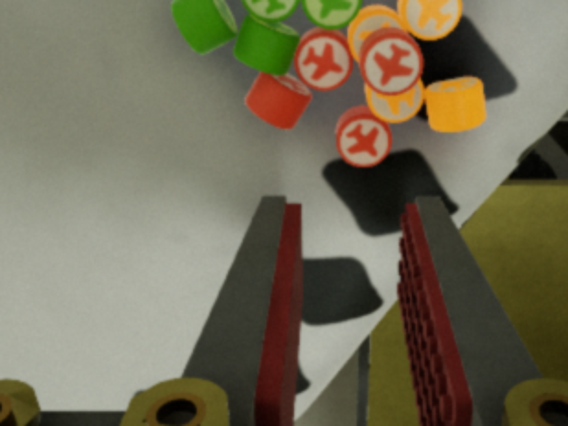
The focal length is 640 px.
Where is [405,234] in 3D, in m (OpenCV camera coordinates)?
(0.022, 0.004, 0.116)

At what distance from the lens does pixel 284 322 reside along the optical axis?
0.294ft

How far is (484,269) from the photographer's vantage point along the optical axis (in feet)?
1.393

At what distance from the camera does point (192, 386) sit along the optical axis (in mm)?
70

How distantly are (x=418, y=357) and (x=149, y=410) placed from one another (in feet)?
0.160

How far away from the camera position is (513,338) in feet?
0.270

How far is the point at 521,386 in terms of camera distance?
0.221 ft

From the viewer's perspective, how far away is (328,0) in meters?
0.124

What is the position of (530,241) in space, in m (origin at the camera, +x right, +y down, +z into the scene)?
(0.162, 0.019, 0.413)

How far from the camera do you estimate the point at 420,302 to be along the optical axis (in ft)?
0.318

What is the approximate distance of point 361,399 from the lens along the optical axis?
65.1 cm

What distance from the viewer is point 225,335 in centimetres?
8.6

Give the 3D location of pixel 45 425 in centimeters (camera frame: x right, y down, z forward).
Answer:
(-2.6, 2.3, 7.3)

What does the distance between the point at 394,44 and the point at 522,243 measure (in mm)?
330

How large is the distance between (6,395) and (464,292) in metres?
0.060
